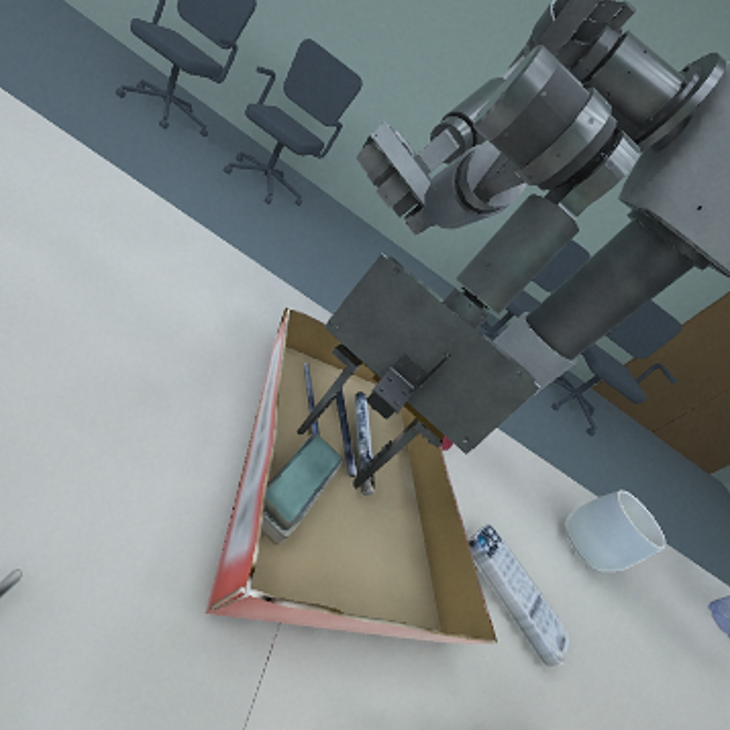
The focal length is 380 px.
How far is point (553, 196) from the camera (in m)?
0.293
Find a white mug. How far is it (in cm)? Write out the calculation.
Position in the image: (631, 539)
Edge pixels: (574, 550), (650, 515)
Apparent span = √((650 - 574)² + (550 - 515)²) = 84 px
Physical span ≈ 12.7 cm
Depth = focal length · physical span / apparent span = 380 · 12.7 / 84 = 57.5 cm
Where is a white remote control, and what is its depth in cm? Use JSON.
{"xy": [531, 608], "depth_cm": 43.0}
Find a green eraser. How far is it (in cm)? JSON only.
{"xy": [290, 492], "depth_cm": 35.7}
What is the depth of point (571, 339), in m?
0.807
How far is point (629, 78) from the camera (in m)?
0.608
